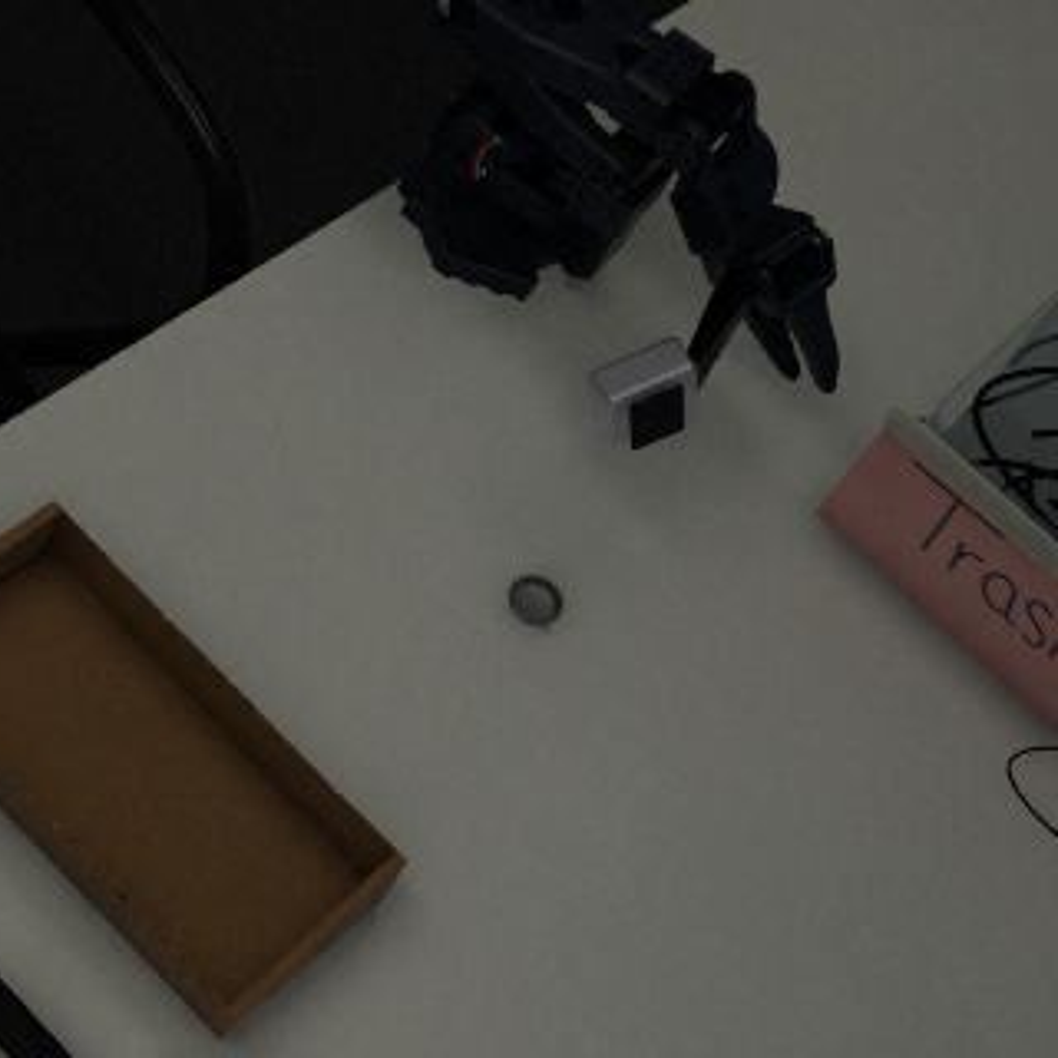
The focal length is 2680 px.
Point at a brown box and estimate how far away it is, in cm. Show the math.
Pixel: (226, 861)
Endpoints: (36, 849), (221, 672)
Size in the image = √((221 - 36)² + (849 - 672)²) = 256 px
Real size ≈ 12.6 cm
Depth = focal length · real size / size in the image = 2680 · 12.6 / 256 = 131.9 cm
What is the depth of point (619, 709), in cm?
139.5
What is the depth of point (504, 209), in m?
1.524
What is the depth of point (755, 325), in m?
1.455
